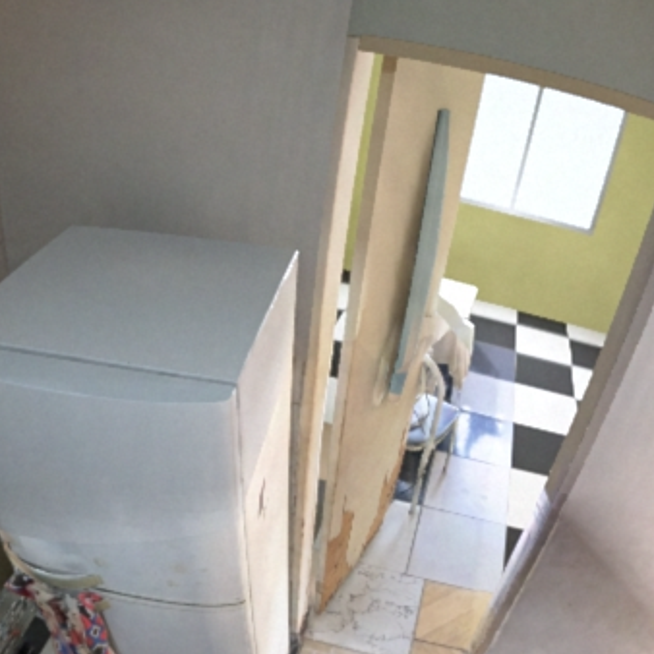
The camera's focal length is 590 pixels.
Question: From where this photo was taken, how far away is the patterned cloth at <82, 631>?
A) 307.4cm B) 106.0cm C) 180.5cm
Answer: B

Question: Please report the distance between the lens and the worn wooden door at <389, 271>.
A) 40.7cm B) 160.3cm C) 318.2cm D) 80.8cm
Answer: B

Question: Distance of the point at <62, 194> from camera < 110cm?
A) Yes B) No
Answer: B

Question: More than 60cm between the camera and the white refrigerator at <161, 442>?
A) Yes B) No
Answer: A

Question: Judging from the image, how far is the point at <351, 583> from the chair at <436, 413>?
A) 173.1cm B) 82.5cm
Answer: B

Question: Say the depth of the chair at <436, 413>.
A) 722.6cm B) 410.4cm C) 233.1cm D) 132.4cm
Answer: C

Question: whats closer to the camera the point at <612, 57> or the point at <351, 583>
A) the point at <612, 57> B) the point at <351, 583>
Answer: A

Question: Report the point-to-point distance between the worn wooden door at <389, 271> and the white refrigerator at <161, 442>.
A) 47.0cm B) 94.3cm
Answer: B

